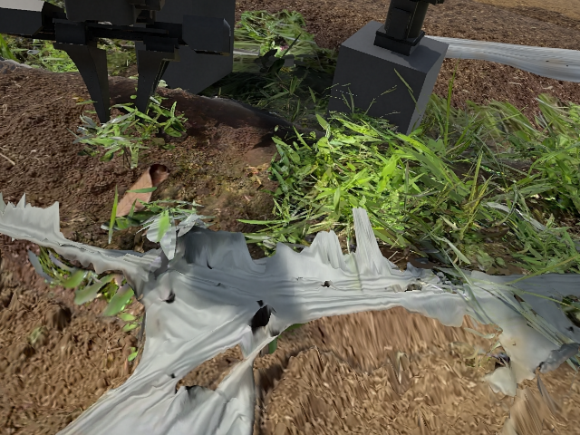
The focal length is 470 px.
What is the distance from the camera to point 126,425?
0.32m

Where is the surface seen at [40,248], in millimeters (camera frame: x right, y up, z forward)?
(-244, -31, 454)

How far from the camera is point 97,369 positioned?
15.58 inches

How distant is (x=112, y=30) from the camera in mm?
411

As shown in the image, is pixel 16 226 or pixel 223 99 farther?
pixel 223 99

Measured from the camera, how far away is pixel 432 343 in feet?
1.46

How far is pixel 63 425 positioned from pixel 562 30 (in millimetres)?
1353

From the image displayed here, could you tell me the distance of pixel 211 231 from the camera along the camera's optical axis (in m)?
0.45

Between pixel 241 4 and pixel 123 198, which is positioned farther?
pixel 241 4

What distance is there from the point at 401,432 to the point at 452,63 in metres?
0.91

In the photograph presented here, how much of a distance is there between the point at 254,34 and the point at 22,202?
77.2cm

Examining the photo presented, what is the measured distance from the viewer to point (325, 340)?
0.43 meters

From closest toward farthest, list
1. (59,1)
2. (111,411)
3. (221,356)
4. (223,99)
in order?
(111,411)
(221,356)
(223,99)
(59,1)

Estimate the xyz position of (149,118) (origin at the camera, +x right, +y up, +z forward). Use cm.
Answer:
(-12.0, 8.4, 39.6)

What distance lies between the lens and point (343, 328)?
435 mm

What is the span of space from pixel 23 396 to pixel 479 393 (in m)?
0.38

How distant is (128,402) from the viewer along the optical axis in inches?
13.11
